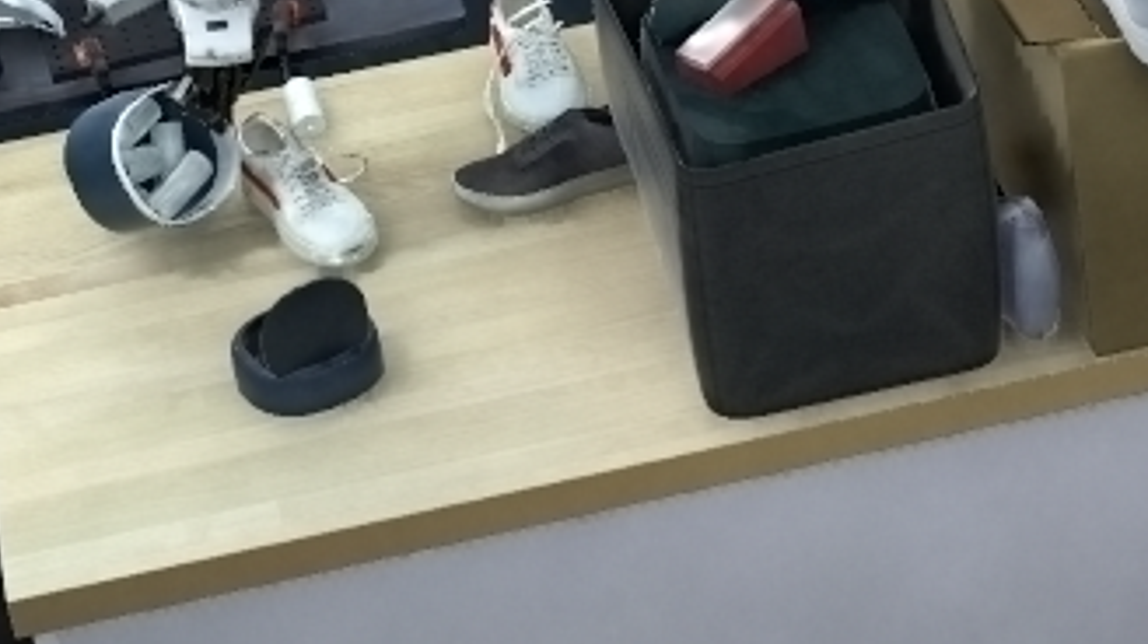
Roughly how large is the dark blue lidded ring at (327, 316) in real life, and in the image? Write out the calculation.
Real span: about 14.2 cm
Edge pixels: (238, 386), (374, 318)
Span in the image = sqrt((374 - 238)^2 + (386 - 318)^2) = 152 px
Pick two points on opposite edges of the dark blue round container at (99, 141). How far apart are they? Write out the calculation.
Real span: about 14.9 cm
Edge pixels: (77, 196), (211, 129)
Span in the image = sqrt((211 - 77)^2 + (196 - 129)^2) = 150 px
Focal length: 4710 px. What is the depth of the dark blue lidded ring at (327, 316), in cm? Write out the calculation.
Depth = focal length * real span / span in the image = 4710 * 14.2 / 152 = 440.0 cm
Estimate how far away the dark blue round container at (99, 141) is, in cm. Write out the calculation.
Depth = focal length * real span / span in the image = 4710 * 14.9 / 150 = 467.9 cm
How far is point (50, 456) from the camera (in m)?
4.383
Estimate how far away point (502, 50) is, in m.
4.860
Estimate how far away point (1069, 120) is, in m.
4.225
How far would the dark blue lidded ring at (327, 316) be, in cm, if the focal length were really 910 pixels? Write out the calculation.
Depth = focal length * real span / span in the image = 910 * 14.2 / 152 = 85.0 cm
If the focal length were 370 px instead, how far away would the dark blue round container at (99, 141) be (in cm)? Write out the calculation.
Depth = focal length * real span / span in the image = 370 * 14.9 / 150 = 36.8 cm
